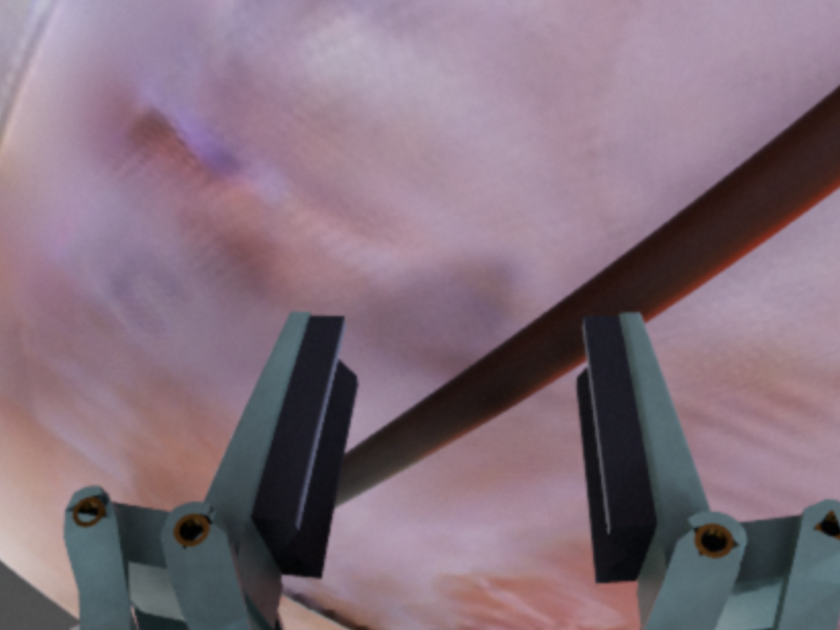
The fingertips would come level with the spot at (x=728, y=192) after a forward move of 1.2cm.
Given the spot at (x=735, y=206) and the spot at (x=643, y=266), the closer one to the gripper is the spot at (x=643, y=266).
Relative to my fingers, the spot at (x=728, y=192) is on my right.
